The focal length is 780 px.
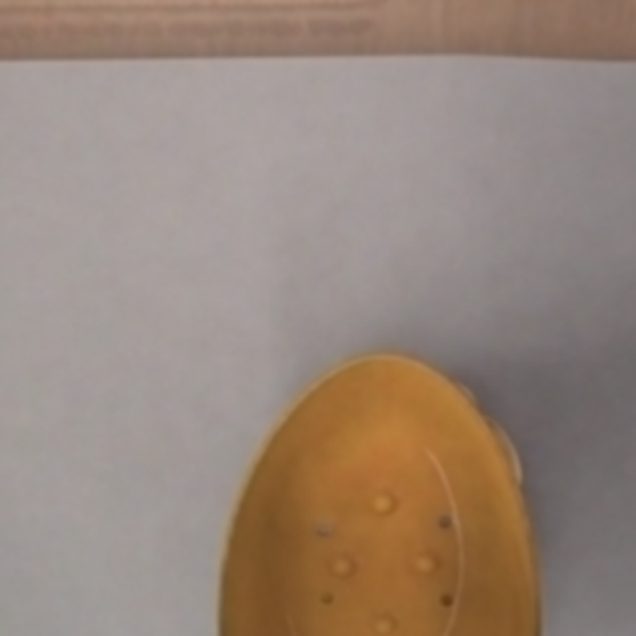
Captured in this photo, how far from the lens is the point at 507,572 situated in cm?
18.7

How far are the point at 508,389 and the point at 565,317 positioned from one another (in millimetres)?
28

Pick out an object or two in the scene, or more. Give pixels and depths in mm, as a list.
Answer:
- yellow soap dish (385, 461): 193 mm

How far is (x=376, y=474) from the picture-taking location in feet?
0.638

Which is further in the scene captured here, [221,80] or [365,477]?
[221,80]

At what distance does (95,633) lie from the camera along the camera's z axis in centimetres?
26.9

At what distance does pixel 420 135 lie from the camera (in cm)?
22.3

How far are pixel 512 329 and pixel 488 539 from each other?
6.9 centimetres

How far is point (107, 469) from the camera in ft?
0.835

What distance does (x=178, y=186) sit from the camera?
0.232m

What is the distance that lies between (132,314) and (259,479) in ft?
0.288

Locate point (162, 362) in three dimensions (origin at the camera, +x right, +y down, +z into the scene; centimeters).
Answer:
(-4.8, 1.4, 24.5)

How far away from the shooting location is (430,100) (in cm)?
22.1

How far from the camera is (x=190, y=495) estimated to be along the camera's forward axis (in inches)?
10.02

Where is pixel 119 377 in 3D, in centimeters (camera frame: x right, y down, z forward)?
(-6.1, 1.9, 24.7)

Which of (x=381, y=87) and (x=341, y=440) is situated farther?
(x=381, y=87)

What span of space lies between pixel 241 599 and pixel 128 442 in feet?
0.270

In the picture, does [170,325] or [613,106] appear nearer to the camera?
[613,106]
